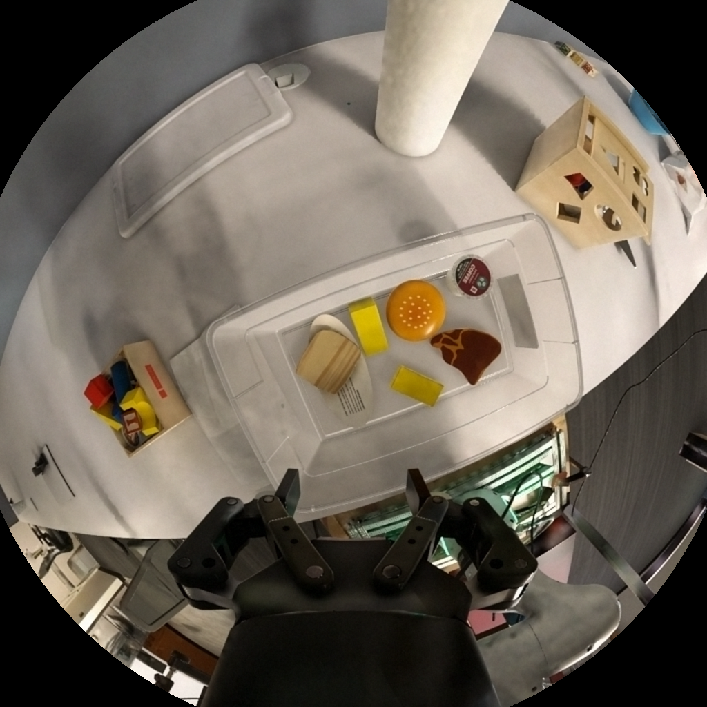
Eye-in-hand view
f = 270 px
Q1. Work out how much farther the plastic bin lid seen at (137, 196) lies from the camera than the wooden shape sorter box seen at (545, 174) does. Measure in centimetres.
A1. Around 7.2 cm.

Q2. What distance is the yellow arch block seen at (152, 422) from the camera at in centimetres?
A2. Around 28.1 cm.

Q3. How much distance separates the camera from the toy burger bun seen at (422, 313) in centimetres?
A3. Around 29.0 cm.

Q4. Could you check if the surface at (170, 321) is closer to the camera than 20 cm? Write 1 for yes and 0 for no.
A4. 0

